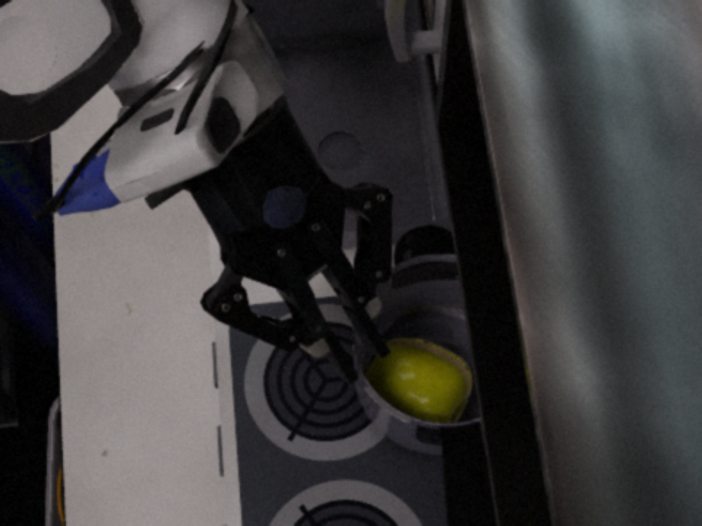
Which is closer to where the photo was taken from, the spot at pixel (209, 366) or the spot at pixel (628, 34)? Answer in JSON.
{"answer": "spot at pixel (628, 34)"}
How far does the camera sit from the spot at pixel (294, 47), in inches? Answer in JSON.
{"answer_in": 42.5}
Give me the range from the camera to the spot at pixel (367, 18). [inches] Answer in JSON.
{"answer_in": 41.7}
Determine the distance from the spot at pixel (165, 46) to the spot at pixel (323, 254). [inches] Answer in JSON.
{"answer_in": 6.3}
I need to know if the spot at pixel (281, 146) is closer than 65 inches to the camera. Answer in JSON.
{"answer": true}
Is the spot at pixel (165, 46) less than 13 inches away from where the picture was taken? Answer in JSON.
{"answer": false}
